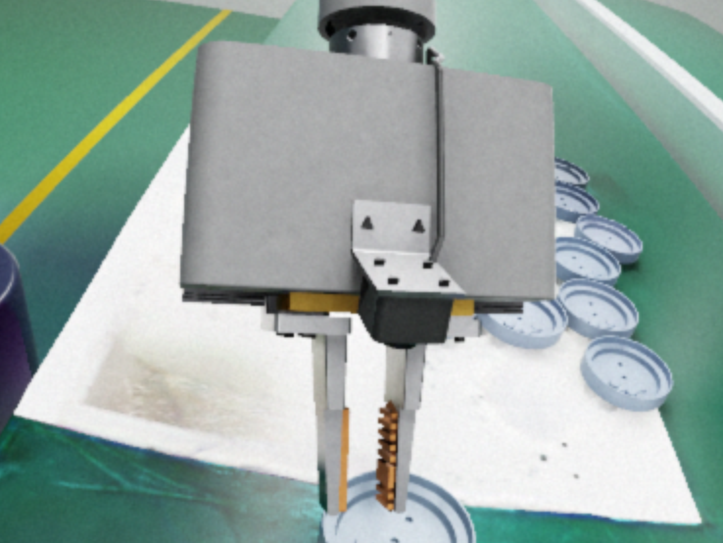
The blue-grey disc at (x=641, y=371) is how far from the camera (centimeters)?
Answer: 45
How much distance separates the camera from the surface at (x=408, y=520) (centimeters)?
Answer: 29
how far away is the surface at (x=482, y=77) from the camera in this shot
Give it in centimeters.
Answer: 25
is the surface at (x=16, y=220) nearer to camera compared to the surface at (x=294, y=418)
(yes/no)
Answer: No.
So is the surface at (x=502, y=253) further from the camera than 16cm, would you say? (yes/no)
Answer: Yes.
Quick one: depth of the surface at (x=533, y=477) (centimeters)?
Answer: 36
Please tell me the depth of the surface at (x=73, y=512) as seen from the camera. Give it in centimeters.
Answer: 29
